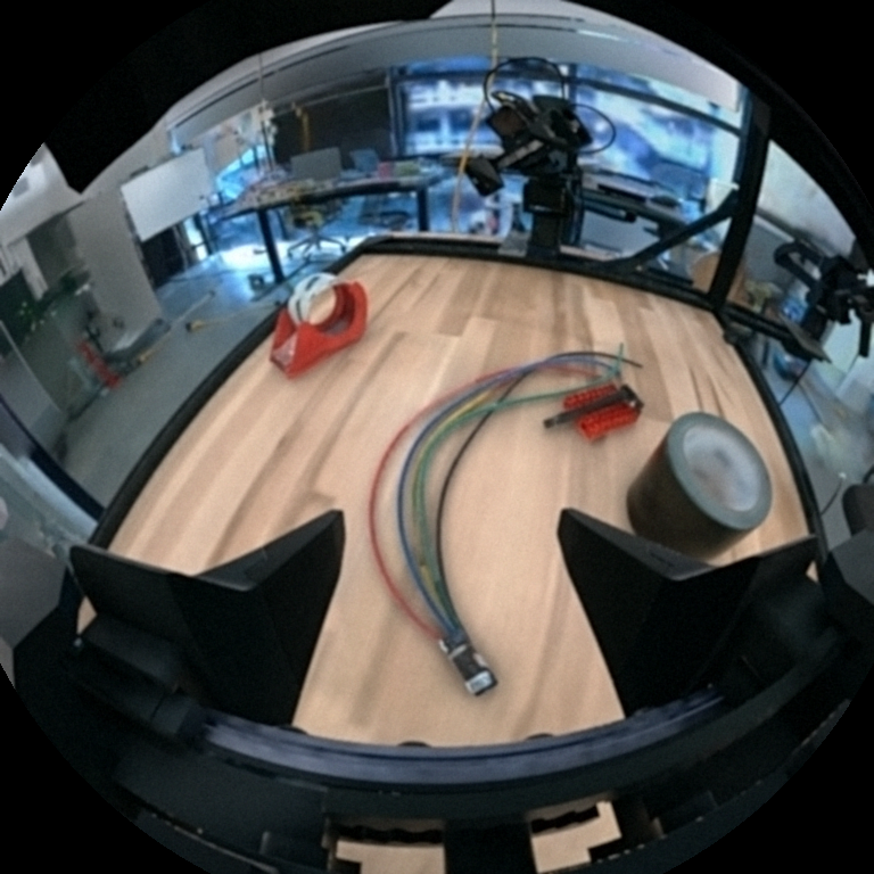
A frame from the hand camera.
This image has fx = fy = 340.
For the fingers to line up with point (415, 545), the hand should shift 18 millimetres to the left.
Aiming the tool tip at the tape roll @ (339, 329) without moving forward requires 126 millimetres to the left and 85 millimetres up.
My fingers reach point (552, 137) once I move 130 millimetres to the right, 316 millimetres up and 241 millimetres forward.
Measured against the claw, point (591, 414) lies right.
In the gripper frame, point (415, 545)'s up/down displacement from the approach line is 80 millimetres down.
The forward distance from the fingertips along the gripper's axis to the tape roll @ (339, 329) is 350 millimetres.
